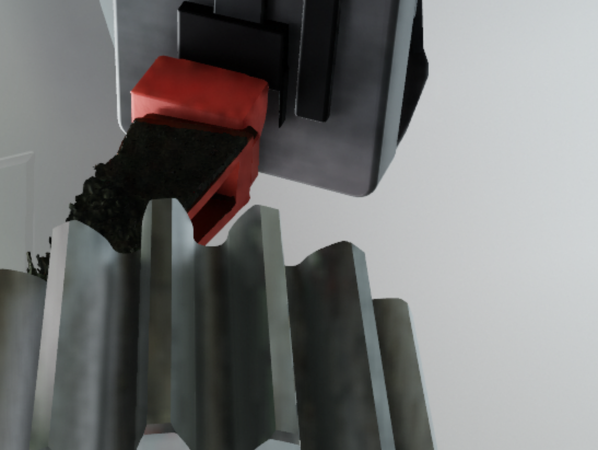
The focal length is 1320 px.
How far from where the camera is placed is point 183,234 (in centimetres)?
10.6

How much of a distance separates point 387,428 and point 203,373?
0.047 ft

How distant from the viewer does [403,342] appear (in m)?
0.113

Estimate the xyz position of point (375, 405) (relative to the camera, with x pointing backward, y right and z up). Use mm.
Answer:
(-98, 6, -13)

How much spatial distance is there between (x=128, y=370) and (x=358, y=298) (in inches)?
0.77

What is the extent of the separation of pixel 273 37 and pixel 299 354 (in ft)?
0.415

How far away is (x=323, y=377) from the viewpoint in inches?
4.02

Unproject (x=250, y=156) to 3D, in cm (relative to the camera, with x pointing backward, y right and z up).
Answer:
(-22.2, -0.8, 1.2)

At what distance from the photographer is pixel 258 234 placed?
106 millimetres

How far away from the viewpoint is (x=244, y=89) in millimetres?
228

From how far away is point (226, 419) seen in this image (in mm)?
97

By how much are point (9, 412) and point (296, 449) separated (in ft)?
0.079

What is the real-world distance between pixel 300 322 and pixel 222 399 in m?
0.013

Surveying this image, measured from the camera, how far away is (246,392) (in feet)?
0.312

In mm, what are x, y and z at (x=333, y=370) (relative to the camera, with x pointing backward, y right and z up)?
(-102, 3, -11)

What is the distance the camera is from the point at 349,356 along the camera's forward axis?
0.335ft

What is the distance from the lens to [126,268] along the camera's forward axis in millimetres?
110
